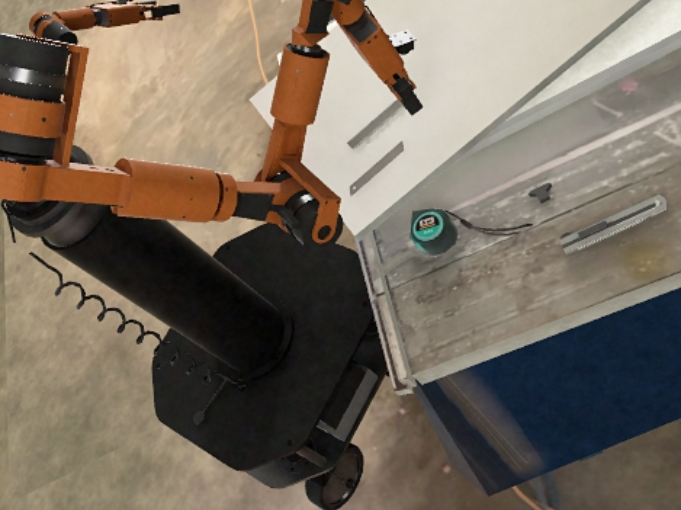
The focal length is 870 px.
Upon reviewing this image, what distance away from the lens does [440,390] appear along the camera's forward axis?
1.39 m

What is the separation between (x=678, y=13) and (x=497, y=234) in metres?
0.41

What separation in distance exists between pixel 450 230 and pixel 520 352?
0.22m

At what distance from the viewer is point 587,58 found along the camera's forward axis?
131.0 cm

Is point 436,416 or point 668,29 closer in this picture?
point 668,29

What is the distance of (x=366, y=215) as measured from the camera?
134.1 centimetres

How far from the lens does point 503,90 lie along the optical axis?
1.33m

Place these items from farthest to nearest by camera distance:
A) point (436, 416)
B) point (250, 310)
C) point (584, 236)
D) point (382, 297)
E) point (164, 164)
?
point (250, 310) → point (436, 416) → point (382, 297) → point (584, 236) → point (164, 164)

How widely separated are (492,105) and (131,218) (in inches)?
23.89

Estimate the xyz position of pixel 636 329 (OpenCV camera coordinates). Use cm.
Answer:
(43.0, 10.6, 131.1)

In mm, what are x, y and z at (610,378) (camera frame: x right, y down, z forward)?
(405, 184, 1360)

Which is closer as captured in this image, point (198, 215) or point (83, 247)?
point (198, 215)

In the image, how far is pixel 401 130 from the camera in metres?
1.39

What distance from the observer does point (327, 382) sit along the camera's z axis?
1.74 meters

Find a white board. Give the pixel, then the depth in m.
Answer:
(628, 45), 1.289 m

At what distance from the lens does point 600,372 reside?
135.5cm

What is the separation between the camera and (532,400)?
4.554ft

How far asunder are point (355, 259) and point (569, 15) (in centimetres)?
70.6
